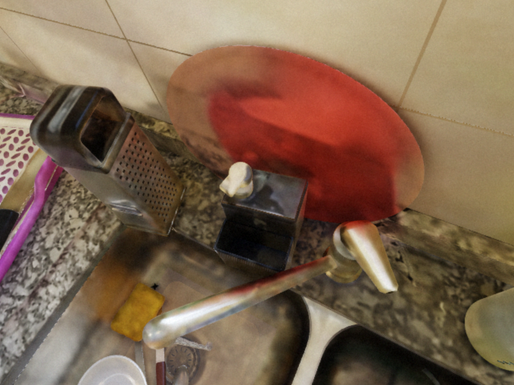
**Question:** How much jaw opening does the steel grater at x=83, y=119 require? [mm]
**Answer:** 97 mm

**Question:** Am I right that the black container at x=276, y=211 is wider than 200 mm? Write 1 for yes and 0 for no.
**Answer:** 0

**Question:** which one closer to camera, the steel grater at x=83, y=119 or the black container at x=276, y=211?
**Answer:** The steel grater

**Question:** Depth estimate for the chrome tap at x=265, y=289, please. [mm]
**Answer:** 299 mm

